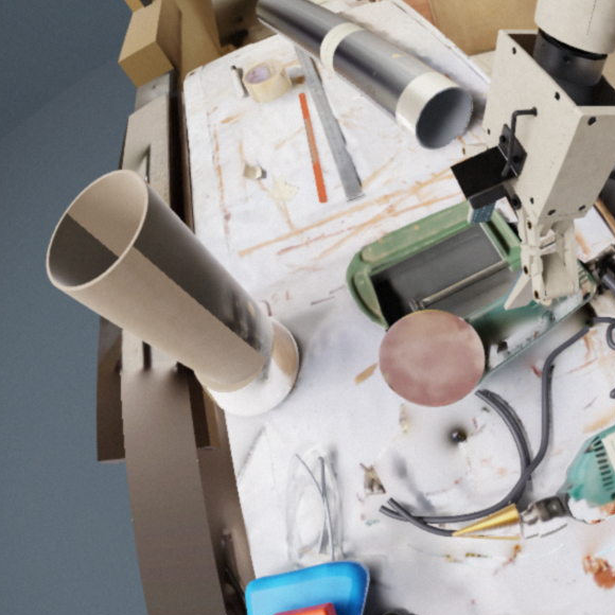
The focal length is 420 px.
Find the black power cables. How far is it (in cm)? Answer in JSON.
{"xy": [517, 435], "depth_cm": 37.9}
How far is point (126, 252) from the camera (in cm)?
24.6
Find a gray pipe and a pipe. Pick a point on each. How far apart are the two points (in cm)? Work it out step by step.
Gray pipe: at (373, 73), depth: about 56.3 cm
Pipe: at (186, 311), depth: about 31.5 cm
Gap in the image plane: about 40.9 cm
Depth gap = 56.3 - 31.5 = 24.8 cm
Total distance = sqrt(gap in the image plane^2 + depth gap^2) = sqrt(40.9^2 + 24.8^2) = 47.8 cm
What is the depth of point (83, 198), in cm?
30.3
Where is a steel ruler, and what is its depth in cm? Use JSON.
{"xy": [338, 152], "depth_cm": 63.6}
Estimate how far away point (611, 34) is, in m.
0.119
